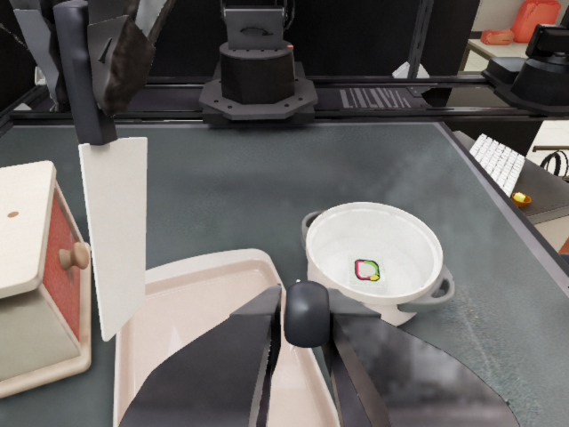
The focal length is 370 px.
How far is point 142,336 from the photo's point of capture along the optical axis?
1.027 feet

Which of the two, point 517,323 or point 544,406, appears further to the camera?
point 517,323

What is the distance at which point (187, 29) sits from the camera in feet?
2.46

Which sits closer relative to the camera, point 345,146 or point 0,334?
point 0,334

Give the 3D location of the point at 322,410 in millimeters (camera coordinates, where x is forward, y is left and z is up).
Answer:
(266, -27, -143)

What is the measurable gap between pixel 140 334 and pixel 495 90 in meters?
0.75

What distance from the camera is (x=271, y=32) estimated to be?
0.58 m

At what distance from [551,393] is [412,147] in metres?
0.39

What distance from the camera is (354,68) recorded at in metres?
0.82

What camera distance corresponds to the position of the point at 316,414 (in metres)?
0.27

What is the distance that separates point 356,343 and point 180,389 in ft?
0.13

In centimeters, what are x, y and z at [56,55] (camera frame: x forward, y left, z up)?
(13.9, 8.7, 6.0)

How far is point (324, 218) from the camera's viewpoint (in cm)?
35.9

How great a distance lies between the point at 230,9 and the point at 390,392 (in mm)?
616

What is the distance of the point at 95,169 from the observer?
15.5 centimetres

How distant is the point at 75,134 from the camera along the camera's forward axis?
1.965ft

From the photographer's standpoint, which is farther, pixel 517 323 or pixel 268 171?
pixel 268 171
